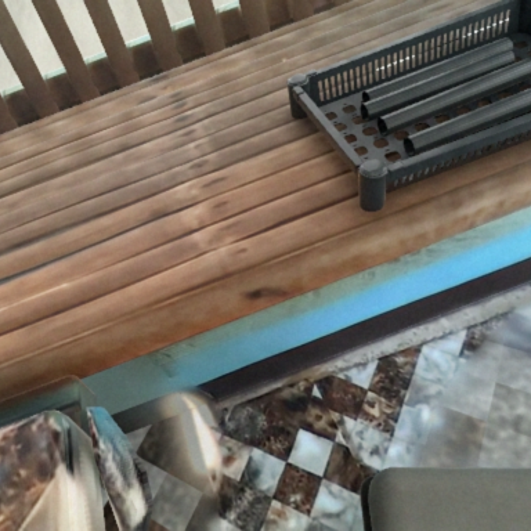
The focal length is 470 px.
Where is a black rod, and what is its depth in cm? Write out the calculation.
Location: (379, 93)
Edges: (362, 95), (512, 42)
Apparent size = sqrt((512 - 362)^2 + (95 - 42)^2) = 159 px
True size: about 14.3 cm
Depth = focal length * true size / apparent size = 470 * 14.3 / 159 = 42.3 cm
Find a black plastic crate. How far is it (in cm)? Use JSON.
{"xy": [306, 85], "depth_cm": 44.9}
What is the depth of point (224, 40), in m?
0.606
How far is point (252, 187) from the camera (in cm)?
43.5
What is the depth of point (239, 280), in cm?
37.9
